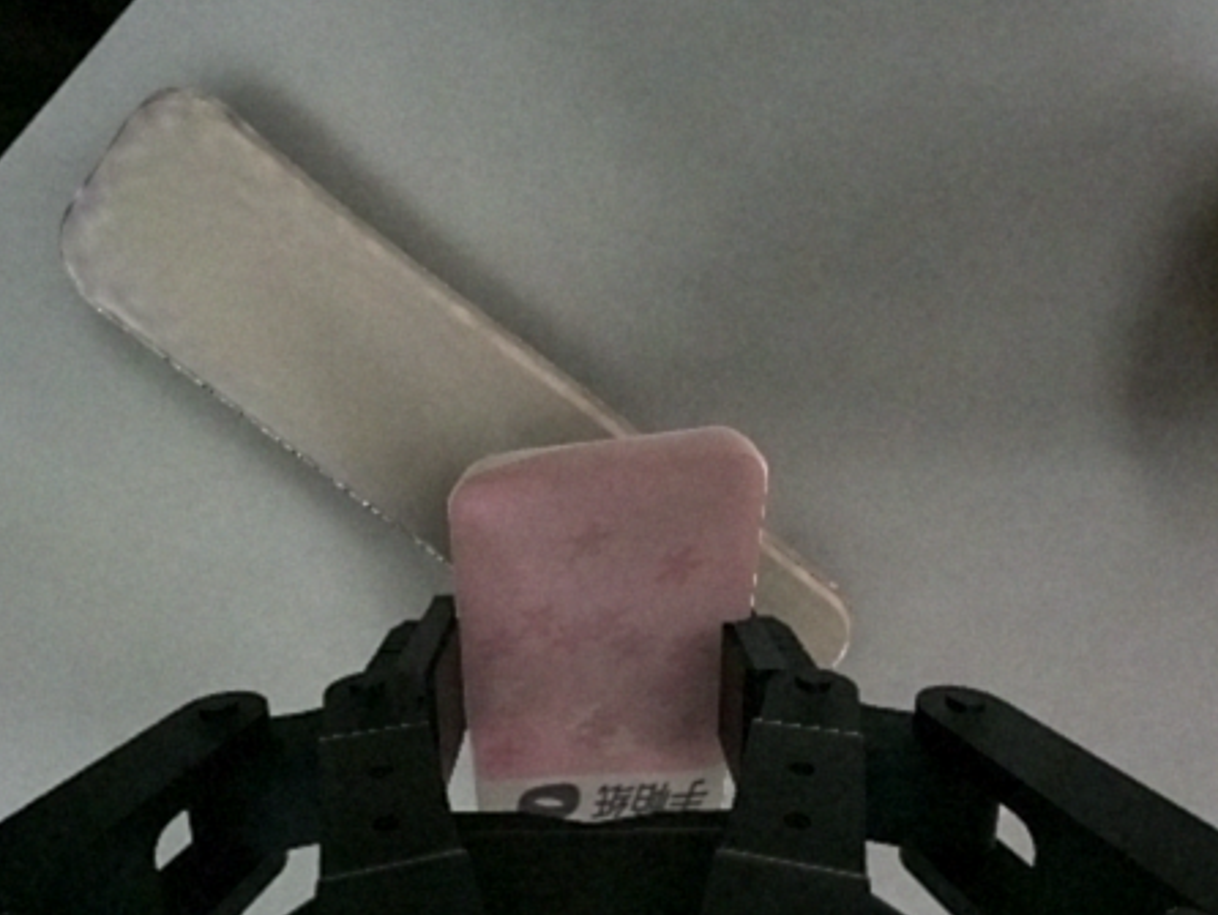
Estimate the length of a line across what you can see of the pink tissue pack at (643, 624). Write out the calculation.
Real size ≈ 5.0 cm
Edge pixels: (462, 642), (750, 614)
Size in pixels = √((750 − 462)² + (642 − 614)²) = 289 px
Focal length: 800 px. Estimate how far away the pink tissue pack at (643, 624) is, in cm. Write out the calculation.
Distance from the camera = focal length × real size / size in pixels = 800 × 5.0 / 289 = 13.8 cm
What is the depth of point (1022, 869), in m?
0.102
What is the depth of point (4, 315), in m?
0.194
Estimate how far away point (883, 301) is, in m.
0.191
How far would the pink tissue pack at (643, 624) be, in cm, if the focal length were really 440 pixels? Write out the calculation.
Distance from the camera = focal length × real size / size in pixels = 440 × 5.0 / 289 = 7.6 cm
